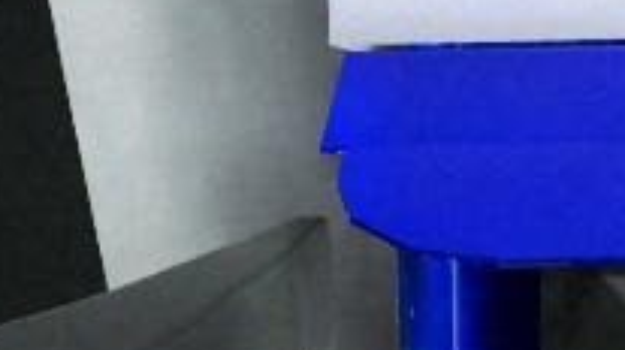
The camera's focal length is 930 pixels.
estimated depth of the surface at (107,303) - 4.9 cm
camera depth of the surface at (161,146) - 11.0 cm
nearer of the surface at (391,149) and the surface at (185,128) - the surface at (391,149)
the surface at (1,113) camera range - 63.7 cm
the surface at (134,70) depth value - 11.0 cm
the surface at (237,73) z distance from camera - 10.8 cm
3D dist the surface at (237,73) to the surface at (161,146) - 1.2 cm
